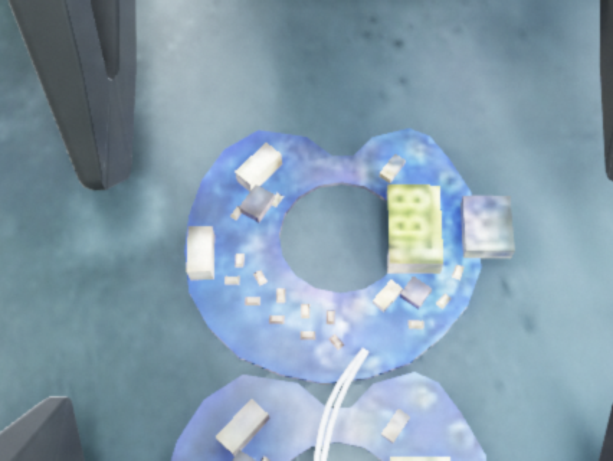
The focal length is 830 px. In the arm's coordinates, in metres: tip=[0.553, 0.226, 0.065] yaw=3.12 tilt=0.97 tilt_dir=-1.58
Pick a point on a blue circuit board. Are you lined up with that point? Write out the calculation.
Blue circuit board: pixel (256, 316)
Spot straight below the gripper: (341, 449)
Error right in the image: about -0.013 m
Error up in the image: about 0.020 m
Image right, in the arm's axes = (cos(yaw), sin(yaw)) = (cos(3.12), sin(3.12)) = (-1.000, 0.022)
Image up, in the arm's axes = (-sin(yaw), cos(yaw)) = (-0.022, -1.000)
Move = error right * image right + error up * image up = -0.013 * (-1.000, 0.022) + 0.020 * (-0.022, -1.000) = (0.013, -0.020) m
Goal = tip + move = (0.553, 0.226) + (0.013, -0.020) = (0.566, 0.206) m
Distance to move = sqrt(0.013^2 + (-0.020)^2) = 0.024 m
Lined up (within 0.02 m)? 0.024 >= 0.02, so no
